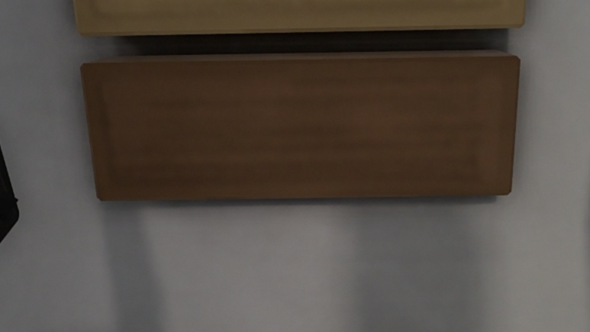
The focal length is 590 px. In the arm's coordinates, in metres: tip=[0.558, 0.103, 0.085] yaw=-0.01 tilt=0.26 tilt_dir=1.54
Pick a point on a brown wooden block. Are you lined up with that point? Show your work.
Brown wooden block: pixel (341, 143)
Going straight down, the gripper lands at: (343, 126)
Gap right in the image ≈ -0.001 m
Gap up in the image ≈ -0.003 m
Image right, in the arm's axes = (cos(yaw), sin(yaw)) = (cos(-0.01), sin(-0.01)) = (1.000, -0.010)
Image up, in the arm's axes = (-sin(yaw), cos(yaw)) = (0.010, 1.000)
Move = gap right · image right + gap up · image up = -0.001 · (1.000, -0.010) + (-0.003) · (0.010, 1.000) = (-0.001, -0.003) m
New position = tip + move = (0.558, 0.103) + (-0.001, -0.003) = (0.557, 0.100) m
Length of the move = √((-0.001)² + (-0.003)²) = 0.003 m
Lined up (within 0.02 m)? 0.003 < 0.02, so yes
